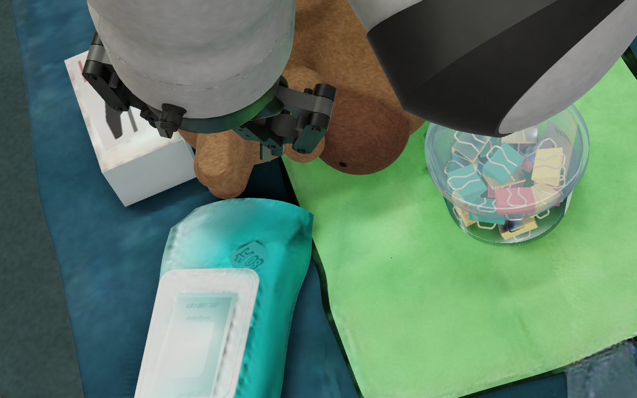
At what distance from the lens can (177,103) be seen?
16.46 inches

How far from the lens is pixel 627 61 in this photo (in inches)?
29.54

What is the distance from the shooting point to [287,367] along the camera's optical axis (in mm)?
675

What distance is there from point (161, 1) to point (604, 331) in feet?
1.426

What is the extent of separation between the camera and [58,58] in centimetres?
87.7

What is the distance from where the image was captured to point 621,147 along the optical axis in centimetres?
71.3

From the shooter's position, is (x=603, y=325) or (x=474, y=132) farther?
(x=603, y=325)

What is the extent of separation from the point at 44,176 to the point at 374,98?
0.305m

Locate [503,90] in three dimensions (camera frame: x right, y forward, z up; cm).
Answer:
(6.2, 31.9, 3.6)

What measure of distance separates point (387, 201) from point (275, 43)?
344mm

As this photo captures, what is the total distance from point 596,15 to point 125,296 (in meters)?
0.504

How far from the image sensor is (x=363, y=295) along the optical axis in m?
0.690

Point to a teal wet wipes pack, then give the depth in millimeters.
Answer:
[213,270], 683 millimeters

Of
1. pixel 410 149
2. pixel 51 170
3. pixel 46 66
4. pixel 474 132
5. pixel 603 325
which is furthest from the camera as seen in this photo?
pixel 46 66

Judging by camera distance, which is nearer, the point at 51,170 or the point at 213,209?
the point at 213,209

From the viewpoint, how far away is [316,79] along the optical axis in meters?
0.678

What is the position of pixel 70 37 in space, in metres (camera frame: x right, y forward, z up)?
(-0.230, 0.887, 0.150)

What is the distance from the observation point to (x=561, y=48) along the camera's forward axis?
31.0 cm
